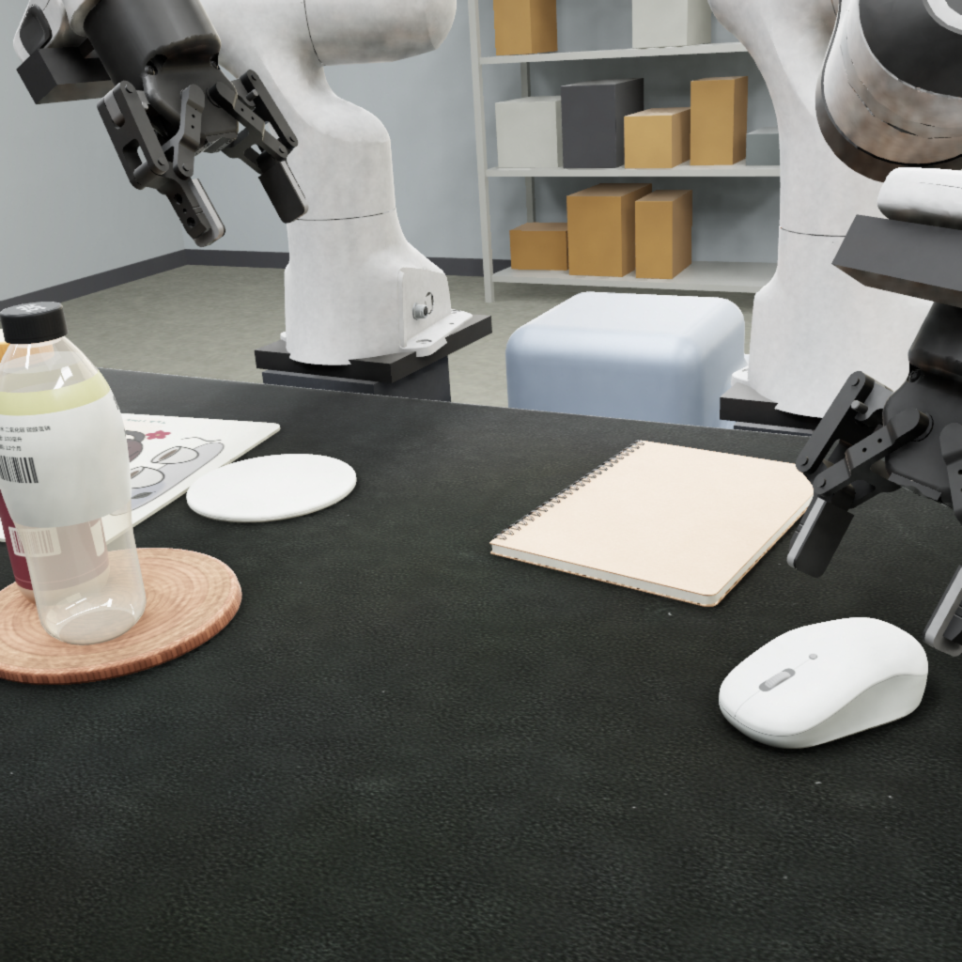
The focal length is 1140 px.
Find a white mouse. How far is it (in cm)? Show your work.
Position in the image: (878, 683)
Edge pixels: (723, 713), (923, 650)
Apparent size = sqrt((923 - 723)**2 + (713 - 650)**2) = 210 px
Real size ~ 10.1 cm
Depth = focal length * real size / apparent size = 1140 * 10.1 / 210 = 54.8 cm
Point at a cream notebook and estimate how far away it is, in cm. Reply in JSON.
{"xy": [692, 524], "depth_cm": 73.3}
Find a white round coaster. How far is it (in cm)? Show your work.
Position in the image: (238, 496)
Edge pixels: (187, 497), (355, 478)
Apparent size = sqrt((355 - 187)**2 + (497 - 478)**2) = 169 px
Real size ~ 12.4 cm
Depth = focal length * real size / apparent size = 1140 * 12.4 / 169 = 83.6 cm
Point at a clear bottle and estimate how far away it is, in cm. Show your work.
Position in the image: (86, 449)
Edge pixels: (48, 341), (85, 645)
Apparent size = sqrt((85 - 48)**2 + (645 - 341)**2) = 306 px
Real size ~ 16.5 cm
Depth = focal length * real size / apparent size = 1140 * 16.5 / 306 = 61.5 cm
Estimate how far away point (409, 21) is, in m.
1.024
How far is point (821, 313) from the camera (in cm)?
88.2
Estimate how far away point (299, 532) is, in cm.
78.0
